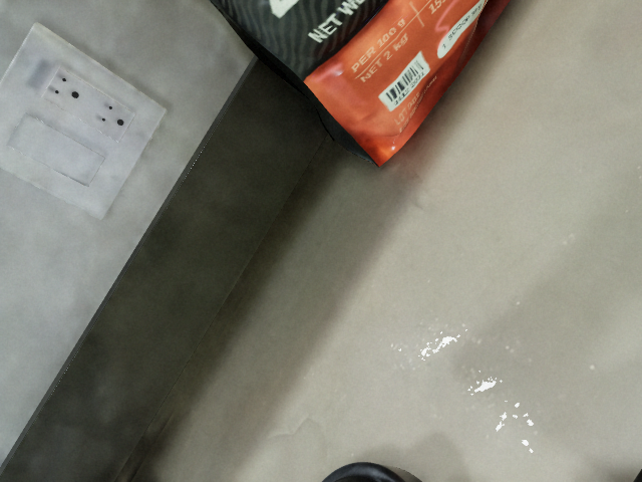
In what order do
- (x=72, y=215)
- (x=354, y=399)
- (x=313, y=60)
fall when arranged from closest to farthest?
1. (x=354, y=399)
2. (x=313, y=60)
3. (x=72, y=215)

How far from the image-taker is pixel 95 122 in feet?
1.221

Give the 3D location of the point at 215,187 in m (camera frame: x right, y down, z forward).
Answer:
(-0.103, -0.052, 0.424)

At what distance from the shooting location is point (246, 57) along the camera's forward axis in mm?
425

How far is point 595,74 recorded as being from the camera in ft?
0.833

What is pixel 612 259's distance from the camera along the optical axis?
0.661ft

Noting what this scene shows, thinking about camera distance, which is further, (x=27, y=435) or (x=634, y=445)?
(x=27, y=435)

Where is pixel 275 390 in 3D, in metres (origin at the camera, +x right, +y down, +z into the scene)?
(-0.035, 0.115, 0.336)

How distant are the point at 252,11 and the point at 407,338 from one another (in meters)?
0.227

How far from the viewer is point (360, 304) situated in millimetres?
310

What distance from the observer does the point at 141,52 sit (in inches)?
15.02

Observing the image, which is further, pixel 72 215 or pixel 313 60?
pixel 72 215

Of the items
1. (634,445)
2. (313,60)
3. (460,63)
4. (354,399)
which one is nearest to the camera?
(634,445)

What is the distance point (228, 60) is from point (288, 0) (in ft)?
0.519

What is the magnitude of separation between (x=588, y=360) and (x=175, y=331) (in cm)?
37.1

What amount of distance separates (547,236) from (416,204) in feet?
0.332

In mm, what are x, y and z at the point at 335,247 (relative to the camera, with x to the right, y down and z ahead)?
(12, 5, 363)

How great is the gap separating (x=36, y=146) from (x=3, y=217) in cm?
6.8

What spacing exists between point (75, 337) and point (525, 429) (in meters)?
0.399

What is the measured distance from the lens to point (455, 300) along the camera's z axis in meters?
0.254

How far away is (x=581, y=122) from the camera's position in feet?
0.809

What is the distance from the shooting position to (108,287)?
0.423m

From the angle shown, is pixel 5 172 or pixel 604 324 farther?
pixel 5 172
